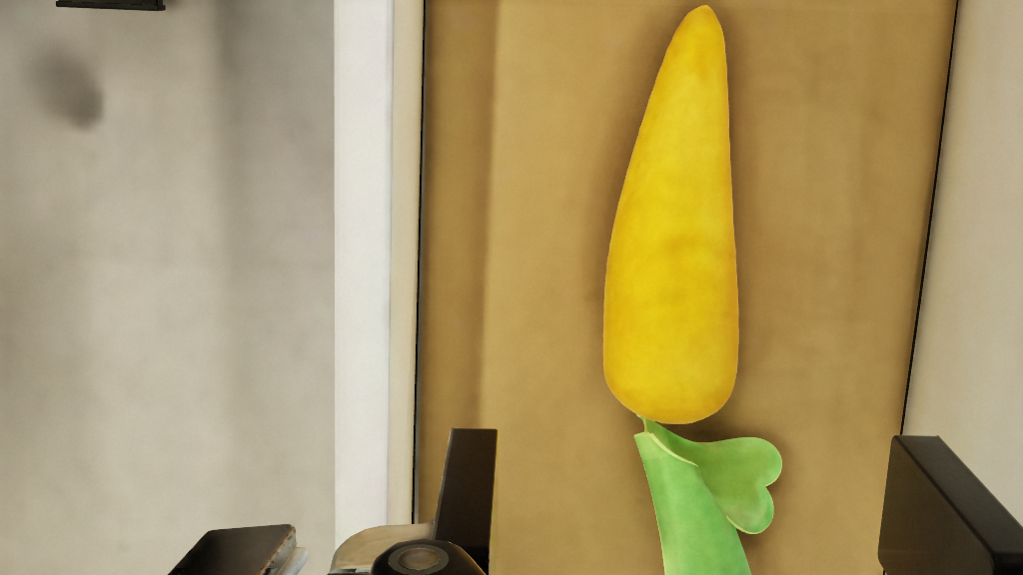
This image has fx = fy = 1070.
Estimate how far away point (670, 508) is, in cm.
28.8
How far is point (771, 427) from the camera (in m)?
0.326
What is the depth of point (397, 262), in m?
0.245
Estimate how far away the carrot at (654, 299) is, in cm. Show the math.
Real size ≈ 3.5 cm
Edges: (604, 306), (738, 288)
Apparent size = √((738 − 604)² + (306 − 288)²) = 135 px
Depth = focal length × real size ÷ apparent size = 1070 × 3.5 ÷ 135 = 27.7 cm
